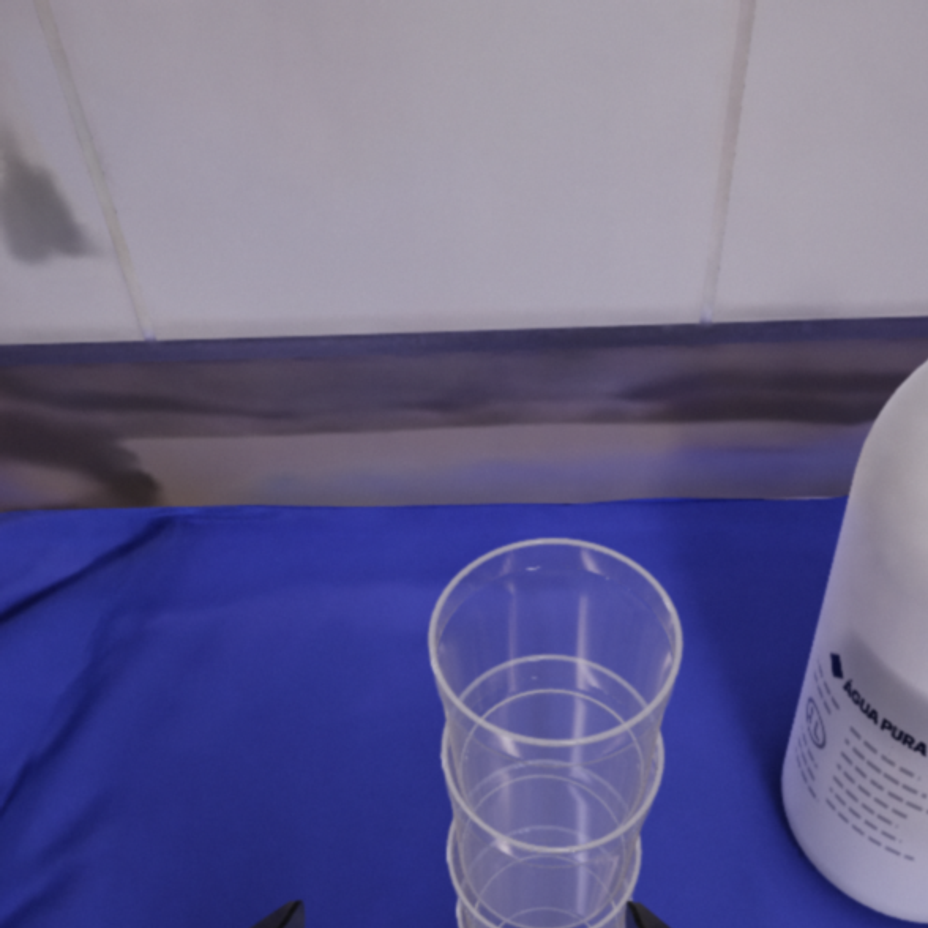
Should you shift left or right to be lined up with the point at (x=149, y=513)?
Left.
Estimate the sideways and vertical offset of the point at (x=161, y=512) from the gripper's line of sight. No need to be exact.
Left 14 centimetres, up 4 centimetres.
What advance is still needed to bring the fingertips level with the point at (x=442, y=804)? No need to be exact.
19 centimetres.
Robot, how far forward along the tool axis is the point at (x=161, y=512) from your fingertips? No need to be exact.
29 centimetres.
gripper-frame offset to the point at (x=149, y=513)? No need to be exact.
Left 14 centimetres, up 4 centimetres, forward 29 centimetres.
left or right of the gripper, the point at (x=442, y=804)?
Left.
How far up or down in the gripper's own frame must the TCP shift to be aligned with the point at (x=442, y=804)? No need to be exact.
Down 6 centimetres.
